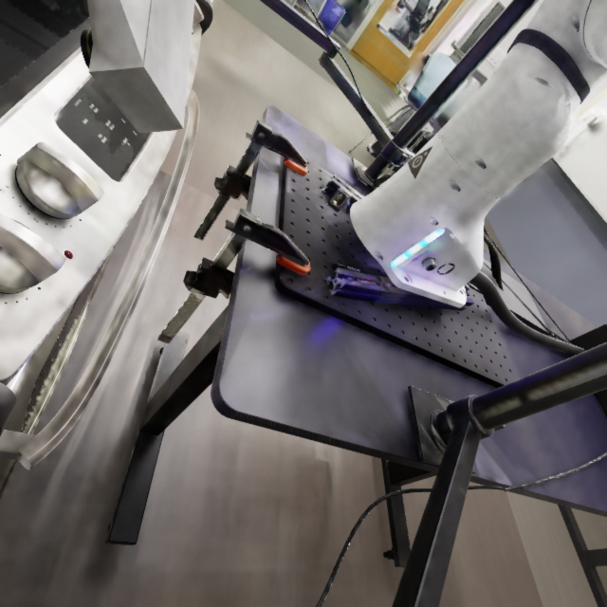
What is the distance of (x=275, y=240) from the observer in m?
0.412

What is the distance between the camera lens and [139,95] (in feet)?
0.482

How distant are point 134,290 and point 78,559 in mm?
809

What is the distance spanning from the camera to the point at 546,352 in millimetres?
808

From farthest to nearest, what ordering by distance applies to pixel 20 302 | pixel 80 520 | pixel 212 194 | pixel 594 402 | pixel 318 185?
pixel 212 194 > pixel 80 520 > pixel 594 402 > pixel 318 185 > pixel 20 302

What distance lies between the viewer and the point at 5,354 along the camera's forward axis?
0.235 metres

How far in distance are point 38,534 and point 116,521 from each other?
16.6 centimetres

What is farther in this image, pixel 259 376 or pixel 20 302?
pixel 259 376

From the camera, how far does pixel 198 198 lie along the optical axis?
5.930 feet

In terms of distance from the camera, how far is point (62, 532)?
0.880 metres

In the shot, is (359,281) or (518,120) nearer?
(518,120)

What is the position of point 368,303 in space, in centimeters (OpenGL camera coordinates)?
(8.5, -0.1, -48.8)

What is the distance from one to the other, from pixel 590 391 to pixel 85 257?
45.0 centimetres

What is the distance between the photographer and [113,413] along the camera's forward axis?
3.543ft

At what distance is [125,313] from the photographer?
1.406ft

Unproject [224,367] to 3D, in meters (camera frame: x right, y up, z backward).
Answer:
(-0.069, -0.056, -0.327)

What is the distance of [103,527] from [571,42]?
1246 millimetres

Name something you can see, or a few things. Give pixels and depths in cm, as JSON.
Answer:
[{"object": "stove knob", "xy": [46, 190], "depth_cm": 27.8}]
